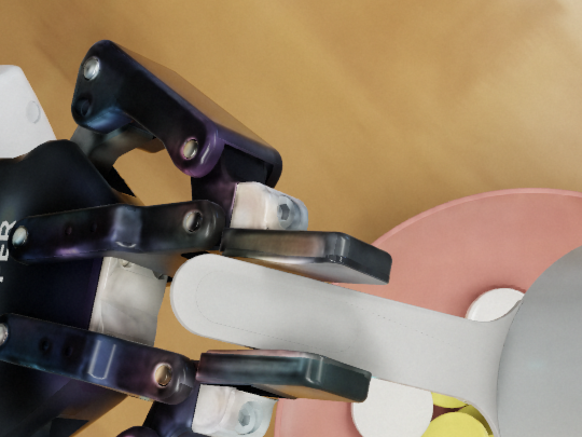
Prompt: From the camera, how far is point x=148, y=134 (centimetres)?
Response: 53.2 centimetres

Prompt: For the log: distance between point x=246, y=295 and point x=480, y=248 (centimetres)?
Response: 25.5 centimetres

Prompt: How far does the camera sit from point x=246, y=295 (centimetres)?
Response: 47.4 centimetres

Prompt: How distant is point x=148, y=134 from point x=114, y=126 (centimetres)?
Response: 1.0 centimetres

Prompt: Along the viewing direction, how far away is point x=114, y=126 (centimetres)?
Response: 52.8 centimetres

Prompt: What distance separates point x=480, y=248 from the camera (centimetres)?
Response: 71.7 centimetres

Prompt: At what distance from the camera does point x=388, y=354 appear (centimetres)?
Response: 48.7 centimetres

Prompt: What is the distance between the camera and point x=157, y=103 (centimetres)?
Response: 50.9 centimetres

